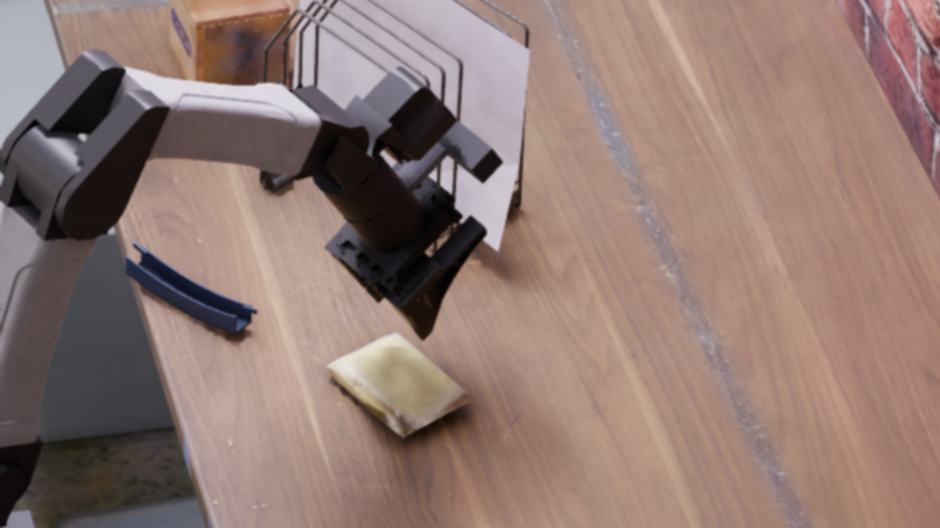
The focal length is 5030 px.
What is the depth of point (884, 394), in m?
4.358
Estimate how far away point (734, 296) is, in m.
4.450
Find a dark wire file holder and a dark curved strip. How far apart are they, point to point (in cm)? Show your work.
Dark wire file holder: pixel (459, 106), depth: about 437.0 cm
Dark curved strip: pixel (185, 297), depth: about 436.4 cm
Offset in the image plane: about 29.0 cm
Depth offset = 437.0 - 436.4 = 0.6 cm
Distance = sqrt(offset in the image plane^2 + depth offset^2) = sqrt(29.0^2 + 0.6^2) = 29.0 cm
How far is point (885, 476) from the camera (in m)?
4.274
